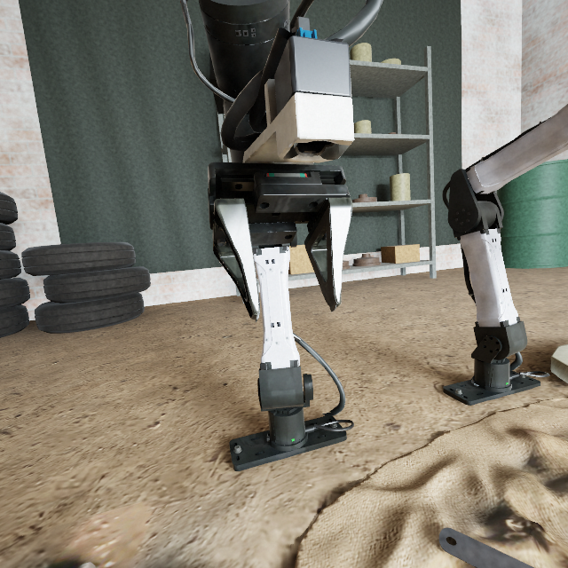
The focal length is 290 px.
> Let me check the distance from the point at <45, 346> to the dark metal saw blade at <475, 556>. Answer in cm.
Roughly 167.9 cm
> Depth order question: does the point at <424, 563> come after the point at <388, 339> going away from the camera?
No
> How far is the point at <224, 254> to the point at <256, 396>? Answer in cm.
Roughly 56.7 cm
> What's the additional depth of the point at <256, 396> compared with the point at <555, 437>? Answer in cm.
Roughly 24.4 cm
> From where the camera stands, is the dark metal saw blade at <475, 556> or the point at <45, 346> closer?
The dark metal saw blade at <475, 556>
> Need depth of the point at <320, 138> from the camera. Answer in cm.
Roughly 13.4 cm
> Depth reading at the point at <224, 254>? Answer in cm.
Roughly 22.7 cm
